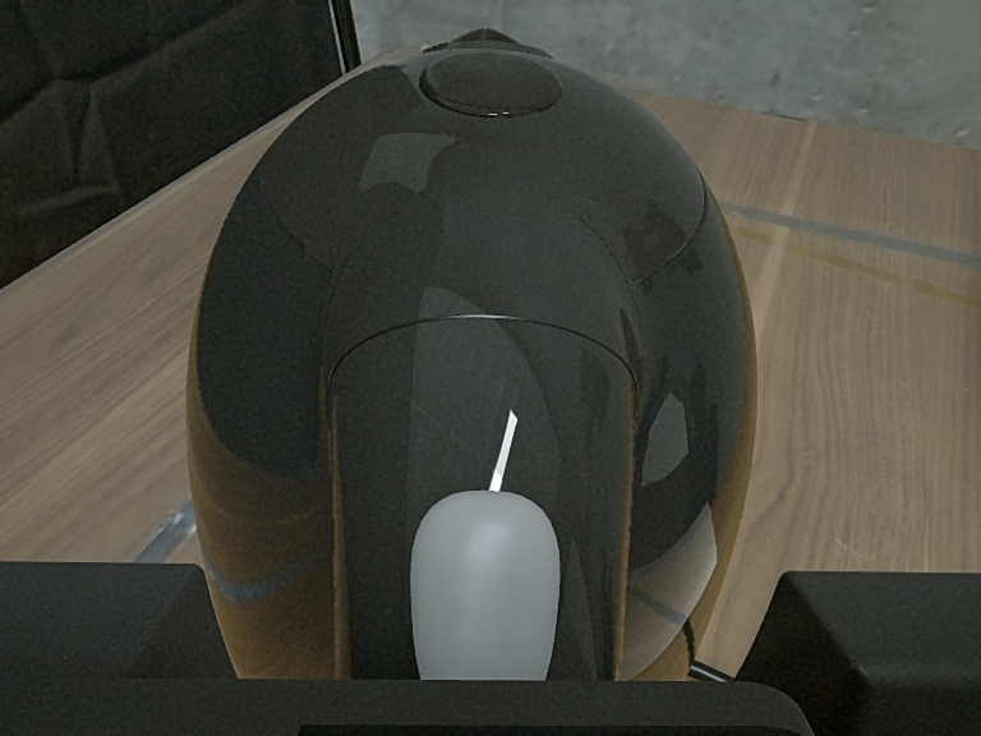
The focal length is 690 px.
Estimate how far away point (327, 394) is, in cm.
10.8
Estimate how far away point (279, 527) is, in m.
0.13
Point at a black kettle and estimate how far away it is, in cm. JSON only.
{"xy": [441, 230], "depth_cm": 10.2}
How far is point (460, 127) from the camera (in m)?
0.12
